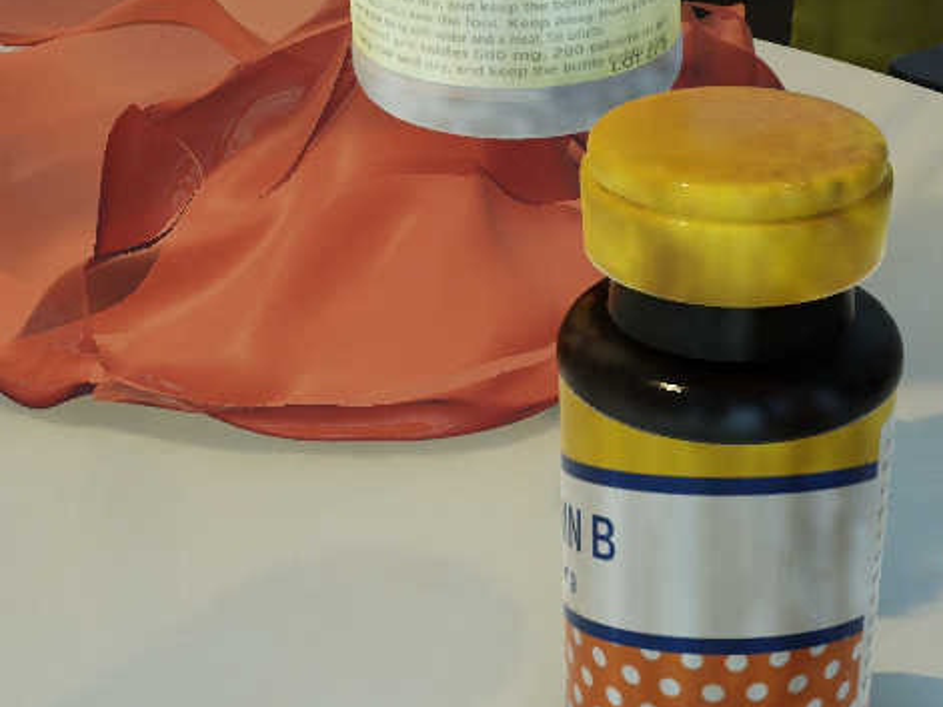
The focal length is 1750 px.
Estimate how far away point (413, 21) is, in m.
0.27
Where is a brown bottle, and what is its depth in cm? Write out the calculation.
Pixel: (767, 633)
Endpoints: (563, 568), (878, 579)
Span in pixels = √((878 - 563)² + (579 - 568)²) = 315 px
Actual span ≈ 4.5 cm
Depth = focal length × actual span / span in pixels = 1750 × 4.5 / 315 = 25.0 cm
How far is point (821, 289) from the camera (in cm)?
21.7
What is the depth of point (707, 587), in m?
0.23
